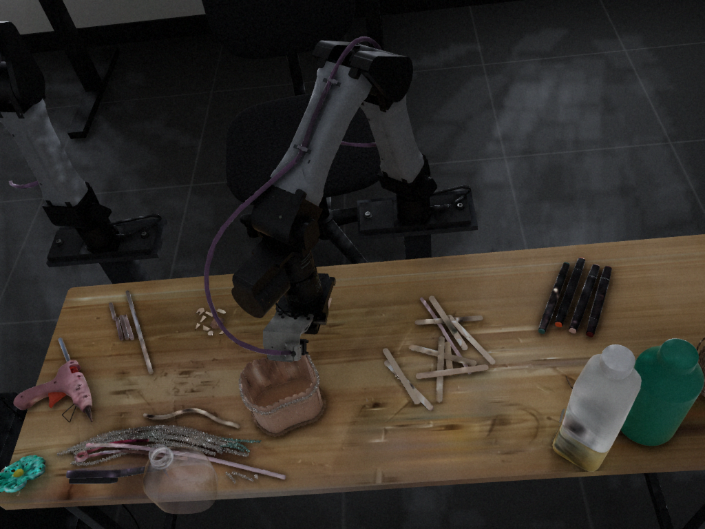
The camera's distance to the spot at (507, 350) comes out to 1031 millimetres.
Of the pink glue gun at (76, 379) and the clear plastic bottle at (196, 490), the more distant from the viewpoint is the pink glue gun.
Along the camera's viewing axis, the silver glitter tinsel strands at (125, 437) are 998 millimetres out.
